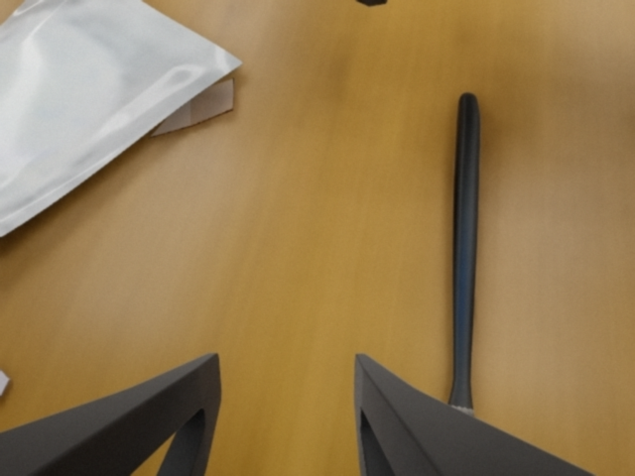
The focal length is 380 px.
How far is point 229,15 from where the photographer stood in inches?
9.35

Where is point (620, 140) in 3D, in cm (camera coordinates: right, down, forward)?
(15.9, -5.1, 19.8)

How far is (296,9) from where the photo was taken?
23.9cm

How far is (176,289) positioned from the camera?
0.559 feet

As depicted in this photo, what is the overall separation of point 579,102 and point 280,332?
0.202m

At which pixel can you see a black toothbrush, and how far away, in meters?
(462, 145), 0.186 meters

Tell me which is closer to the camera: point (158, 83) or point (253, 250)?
point (253, 250)

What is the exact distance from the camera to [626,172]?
191 millimetres

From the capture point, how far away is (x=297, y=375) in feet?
0.512

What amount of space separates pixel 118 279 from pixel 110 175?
5.7 cm

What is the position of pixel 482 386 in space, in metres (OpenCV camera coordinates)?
(0.067, 0.060, 0.153)

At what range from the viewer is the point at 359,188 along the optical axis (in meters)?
0.189

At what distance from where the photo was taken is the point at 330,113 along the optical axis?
20.7 centimetres

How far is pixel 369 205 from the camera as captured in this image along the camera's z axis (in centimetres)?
18.5

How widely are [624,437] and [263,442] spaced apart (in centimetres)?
13.9

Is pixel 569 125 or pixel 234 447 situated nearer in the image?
pixel 234 447

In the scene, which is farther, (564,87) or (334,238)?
(564,87)

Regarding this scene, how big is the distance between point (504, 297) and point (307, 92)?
14.7cm
